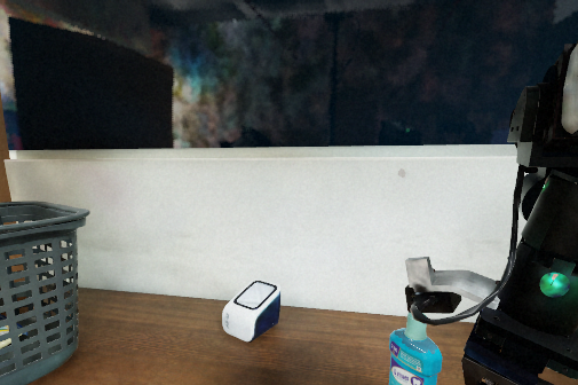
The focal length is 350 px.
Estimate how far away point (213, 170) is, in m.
0.825
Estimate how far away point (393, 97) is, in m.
0.741
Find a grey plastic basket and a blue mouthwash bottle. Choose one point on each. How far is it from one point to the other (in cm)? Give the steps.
Grey plastic basket: at (24, 362), depth ≈ 59.8 cm
Blue mouthwash bottle: at (420, 376), depth ≈ 44.9 cm
Offset in the image plane ≈ 62.8 cm
Depth offset = 59.8 − 44.9 = 14.9 cm
Distance = √(offset in the image plane² + depth offset²) = √(62.8² + 14.9²) = 64.5 cm
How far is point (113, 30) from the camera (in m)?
0.837
